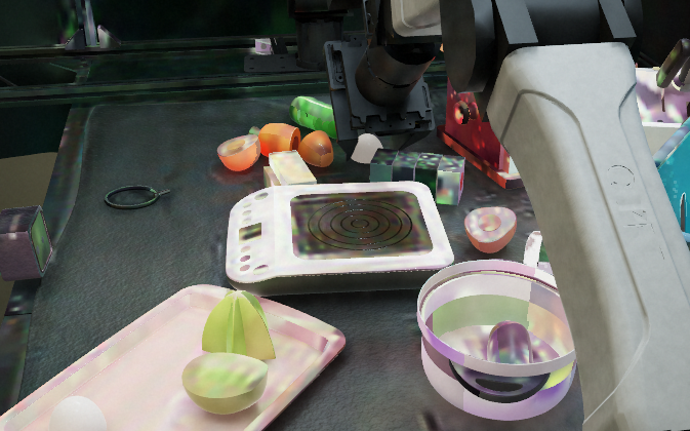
Is the distance from the camera to the point at x=224, y=351 greater than the distance to the white egg near x=65, y=425? Answer yes or no. Yes
distance camera the red box near x=512, y=177 88.4 cm
How far is the point at x=287, y=166 away from the point at x=224, y=351? 26.2 cm
Can you tell me whether the point at x=516, y=17 or the point at x=257, y=312 is closer to the camera? The point at x=516, y=17
how much farther is the point at x=287, y=166 compared to the point at x=563, y=302 44.5 cm
What's the distance from my viewpoint to the white induction stove near x=289, y=239? 73.2 cm
From this vantage point, how far off is the point at x=371, y=268? 69.2 cm
Tell me the distance from the viewpoint to the point at x=555, y=87. 42.0 cm
